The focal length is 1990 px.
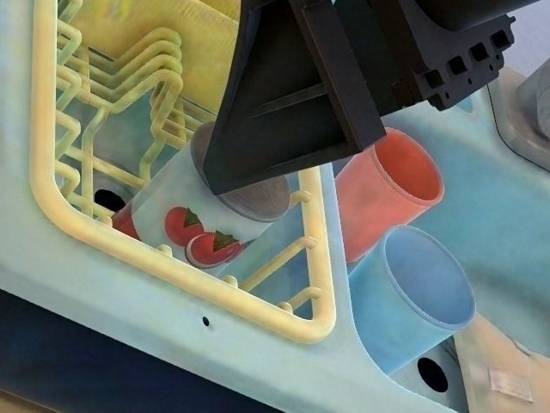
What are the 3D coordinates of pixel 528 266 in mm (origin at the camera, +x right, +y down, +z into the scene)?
(122, 29, 958)

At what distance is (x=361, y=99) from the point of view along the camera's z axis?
67.1 centimetres

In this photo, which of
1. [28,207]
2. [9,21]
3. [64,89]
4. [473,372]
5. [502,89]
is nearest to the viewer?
[28,207]

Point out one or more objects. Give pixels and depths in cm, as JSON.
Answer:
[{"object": "yellow dish rack", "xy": [164, 48], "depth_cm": 80.8}]

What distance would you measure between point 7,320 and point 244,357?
0.085 metres

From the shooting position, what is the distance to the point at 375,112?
677 mm

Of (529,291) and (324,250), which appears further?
(529,291)

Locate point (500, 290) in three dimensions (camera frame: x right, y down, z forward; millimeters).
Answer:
(109, 40, 961)

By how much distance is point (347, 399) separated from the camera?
0.728 meters

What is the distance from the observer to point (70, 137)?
28.25 inches

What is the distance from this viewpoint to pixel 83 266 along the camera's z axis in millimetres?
679

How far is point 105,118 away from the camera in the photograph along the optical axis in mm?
802

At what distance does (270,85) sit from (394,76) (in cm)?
7.5

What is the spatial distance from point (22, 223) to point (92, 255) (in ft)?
0.092

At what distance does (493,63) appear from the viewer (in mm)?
719

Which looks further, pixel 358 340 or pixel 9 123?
pixel 358 340

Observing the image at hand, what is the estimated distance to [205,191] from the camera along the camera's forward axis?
73.7cm

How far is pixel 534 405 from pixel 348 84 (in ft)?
0.875
